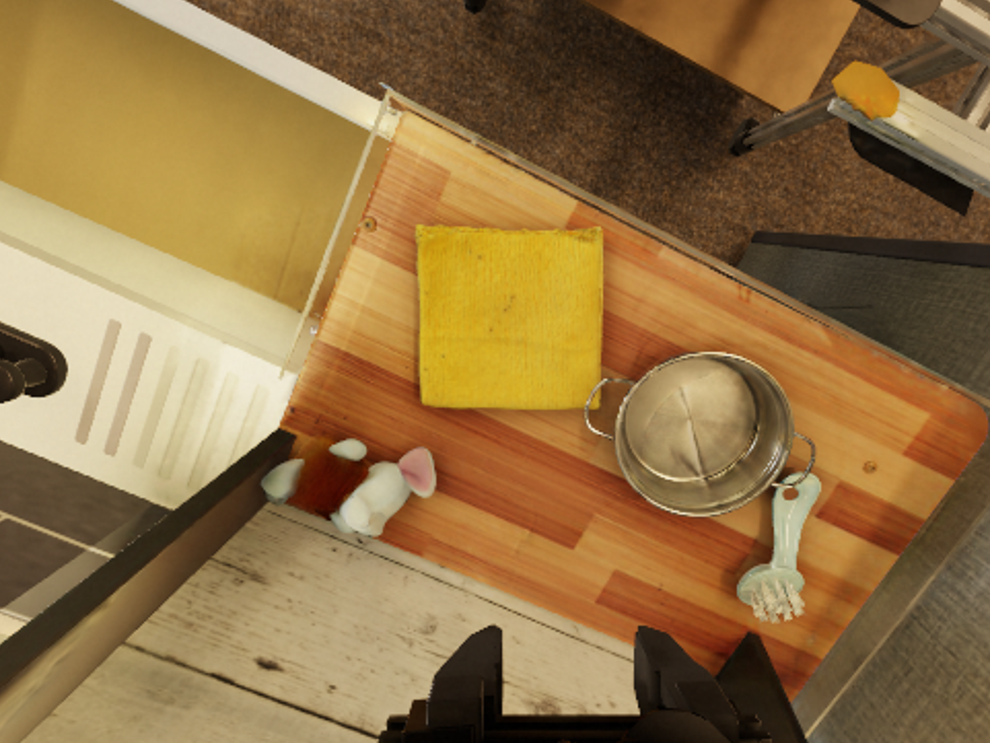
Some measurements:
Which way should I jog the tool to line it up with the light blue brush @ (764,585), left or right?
right
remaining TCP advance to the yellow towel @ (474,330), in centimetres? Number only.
9.8
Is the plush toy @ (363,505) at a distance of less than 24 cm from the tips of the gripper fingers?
yes
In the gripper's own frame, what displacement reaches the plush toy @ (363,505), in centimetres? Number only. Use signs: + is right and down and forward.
(-10.9, -3.2, 11.0)
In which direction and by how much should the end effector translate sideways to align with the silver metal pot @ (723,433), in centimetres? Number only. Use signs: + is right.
10.1
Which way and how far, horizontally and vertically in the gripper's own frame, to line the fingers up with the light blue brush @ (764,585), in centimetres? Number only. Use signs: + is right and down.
(12.6, 2.1)
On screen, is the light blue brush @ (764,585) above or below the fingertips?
above
